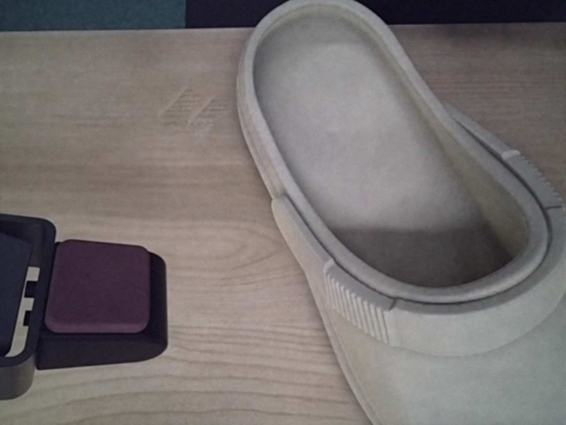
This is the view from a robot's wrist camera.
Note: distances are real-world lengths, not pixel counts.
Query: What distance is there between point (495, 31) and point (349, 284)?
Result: around 0.181 meters
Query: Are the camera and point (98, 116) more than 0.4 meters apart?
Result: no
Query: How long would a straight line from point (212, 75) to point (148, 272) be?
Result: around 0.167 meters
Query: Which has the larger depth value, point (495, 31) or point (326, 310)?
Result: point (495, 31)
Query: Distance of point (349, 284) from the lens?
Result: around 0.140 meters
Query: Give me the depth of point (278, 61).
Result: around 0.200 meters
